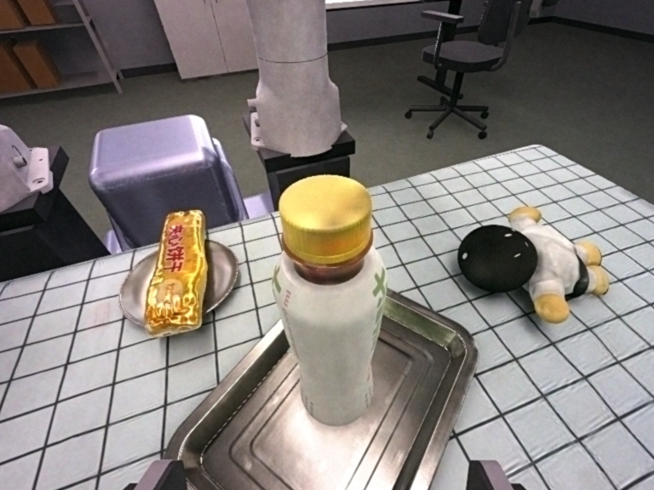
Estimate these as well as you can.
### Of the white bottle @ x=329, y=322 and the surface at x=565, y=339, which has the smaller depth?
The white bottle @ x=329, y=322.

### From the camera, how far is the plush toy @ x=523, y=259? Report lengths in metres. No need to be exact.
0.30 metres.

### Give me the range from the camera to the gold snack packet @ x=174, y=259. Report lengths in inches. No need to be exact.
13 inches.

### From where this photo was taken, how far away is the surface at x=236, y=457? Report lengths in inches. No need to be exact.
10 inches.

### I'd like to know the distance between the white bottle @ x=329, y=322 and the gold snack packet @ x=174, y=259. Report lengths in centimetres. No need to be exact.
24 centimetres.

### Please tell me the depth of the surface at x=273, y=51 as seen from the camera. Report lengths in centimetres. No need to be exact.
46 centimetres.

